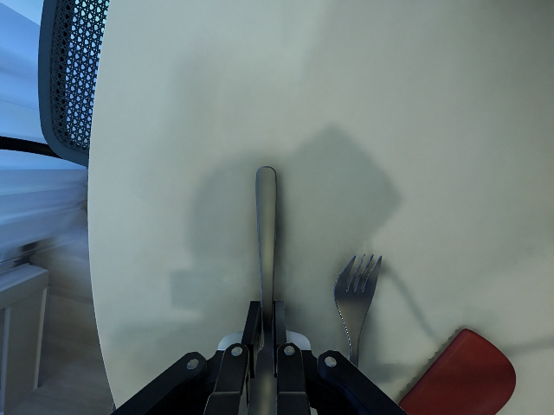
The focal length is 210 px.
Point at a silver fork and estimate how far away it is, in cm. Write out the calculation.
Location: (355, 315)
Endpoints: (335, 303), (367, 311)
Size in the image = sqrt((367 - 335)^2 + (311 - 303)^2) = 33 px
Real size: about 2.3 cm
Distance from the camera = focal length * real size / size in the image = 210 * 2.3 / 33 = 14.6 cm
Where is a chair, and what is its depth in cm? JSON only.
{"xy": [52, 30], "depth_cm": 39.3}
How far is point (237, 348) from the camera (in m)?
0.103
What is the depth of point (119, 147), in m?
0.132
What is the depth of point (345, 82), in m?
0.124
